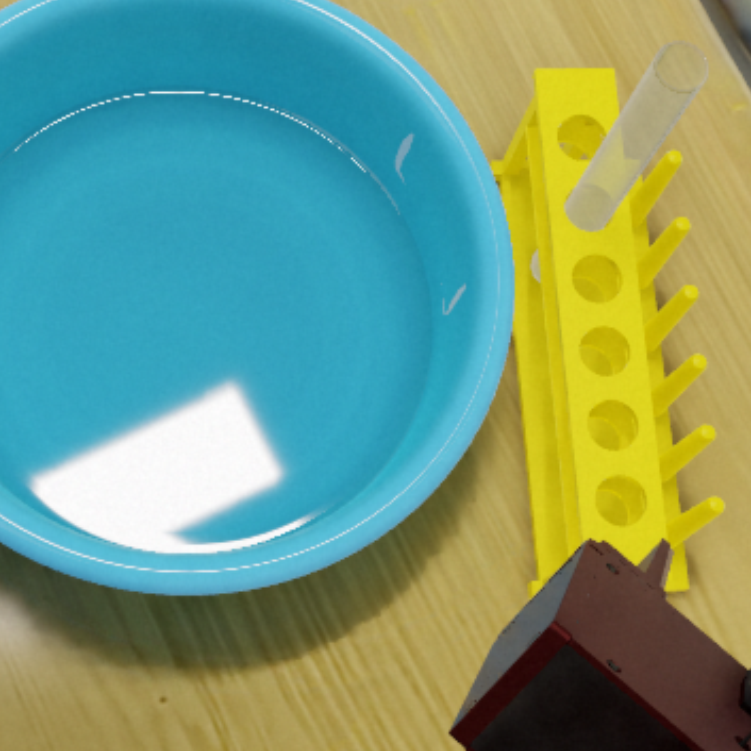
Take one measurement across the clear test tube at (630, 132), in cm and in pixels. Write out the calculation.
Actual span ≈ 1.9 cm
Endpoints: (615, 121), (656, 151)
Span in pixels = √((656 − 615)² + (151 − 121)²) = 51 px
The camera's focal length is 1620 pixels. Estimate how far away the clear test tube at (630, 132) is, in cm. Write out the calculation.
Distance from the camera = focal length × actual span ÷ span in pixels = 1620 × 1.9 ÷ 51 = 60.4 cm
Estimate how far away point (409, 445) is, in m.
0.675
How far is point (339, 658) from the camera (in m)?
0.714
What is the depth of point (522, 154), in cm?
74.5
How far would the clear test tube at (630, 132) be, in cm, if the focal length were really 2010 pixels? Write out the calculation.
Distance from the camera = focal length × actual span ÷ span in pixels = 2010 × 1.9 ÷ 51 = 74.9 cm
